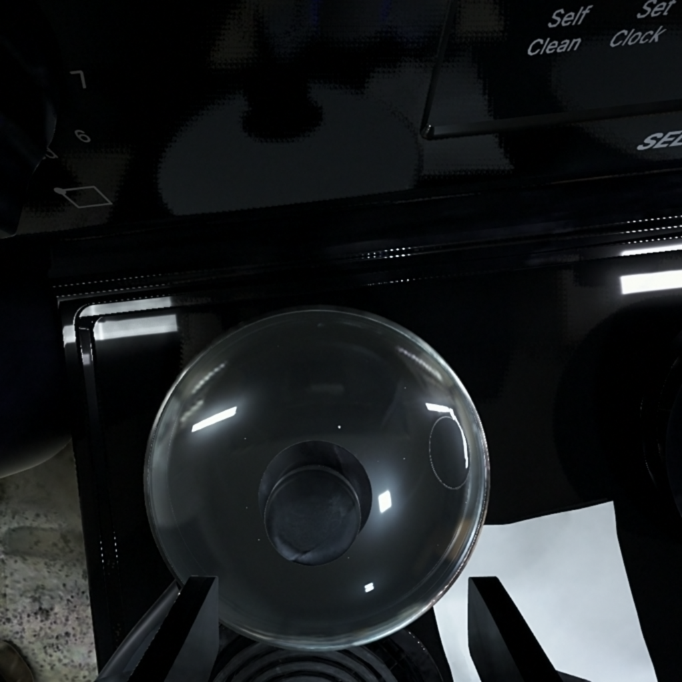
camera range to the round cookware at pixel column 286, row 433: 17 centimetres.
camera depth of the spot at column 578, row 279: 30 centimetres.
direct distance the spot at column 38, row 637–the round cookware at pixel column 286, row 433: 40 centimetres.
the spot at column 515, row 467 rearward offset from the spot at column 602, row 118: 18 centimetres.
how much farther the spot at column 65, row 482 is than the spot at column 125, row 561: 5 centimetres.
real distance the spot at column 336, row 137 to the spot at column 578, row 279: 27 centimetres.
